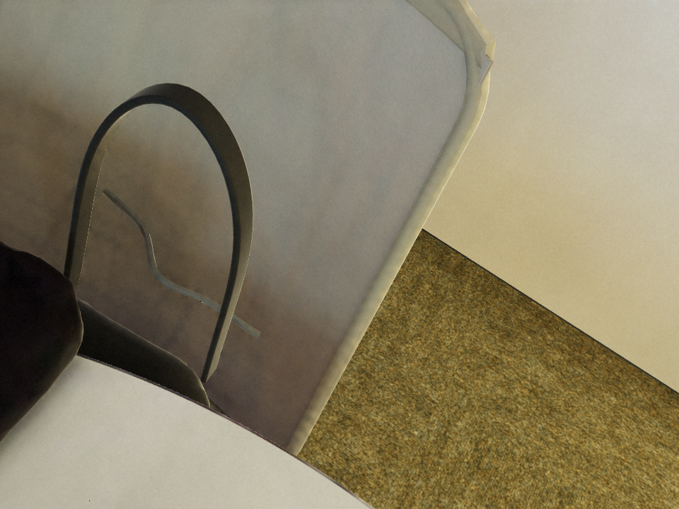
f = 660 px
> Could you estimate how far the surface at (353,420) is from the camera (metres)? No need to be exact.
1.3 meters.
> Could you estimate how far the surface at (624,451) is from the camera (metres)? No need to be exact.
1.4 meters.
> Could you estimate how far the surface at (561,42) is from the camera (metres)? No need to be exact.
1.3 meters.
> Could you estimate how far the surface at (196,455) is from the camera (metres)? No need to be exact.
0.4 meters.
